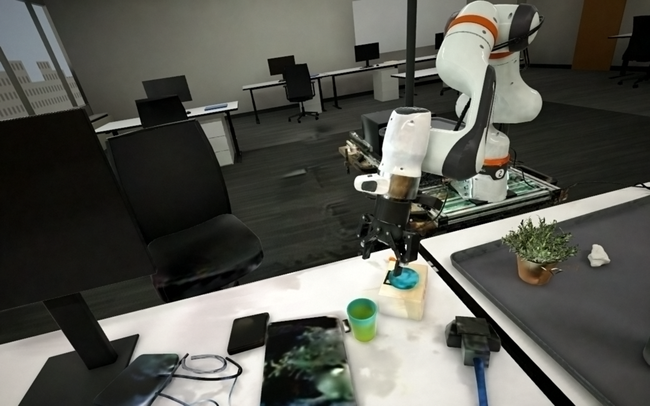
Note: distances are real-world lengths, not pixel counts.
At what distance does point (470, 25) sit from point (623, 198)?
86.3 centimetres

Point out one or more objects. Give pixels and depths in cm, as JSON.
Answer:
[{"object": "beige box", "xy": [405, 301], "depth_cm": 73.4}, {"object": "flat black box", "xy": [249, 332], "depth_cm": 76.3}, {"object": "potted plant", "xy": [530, 262], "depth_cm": 75.3}, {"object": "ladle", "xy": [481, 333], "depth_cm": 64.1}]

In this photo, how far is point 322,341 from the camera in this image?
72.0 cm

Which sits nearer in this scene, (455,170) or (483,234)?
(455,170)

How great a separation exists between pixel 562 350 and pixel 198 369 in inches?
29.02

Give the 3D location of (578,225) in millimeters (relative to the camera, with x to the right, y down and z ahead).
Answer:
(766, 67, 975)

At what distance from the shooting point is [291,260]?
2.311 metres

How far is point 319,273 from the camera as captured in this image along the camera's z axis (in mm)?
952

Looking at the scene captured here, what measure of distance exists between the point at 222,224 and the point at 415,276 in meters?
1.261

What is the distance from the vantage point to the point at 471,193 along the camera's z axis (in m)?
1.206

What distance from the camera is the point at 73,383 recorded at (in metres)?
0.709

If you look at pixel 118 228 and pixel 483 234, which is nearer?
pixel 118 228

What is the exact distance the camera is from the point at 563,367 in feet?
1.933

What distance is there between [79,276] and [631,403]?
98.1 cm

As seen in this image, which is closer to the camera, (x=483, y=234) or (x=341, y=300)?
(x=341, y=300)

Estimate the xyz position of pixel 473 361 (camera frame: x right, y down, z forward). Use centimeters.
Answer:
(28.3, 30.2, 61.5)

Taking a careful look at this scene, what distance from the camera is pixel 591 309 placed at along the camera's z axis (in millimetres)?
699

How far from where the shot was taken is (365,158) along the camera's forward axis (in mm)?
1775
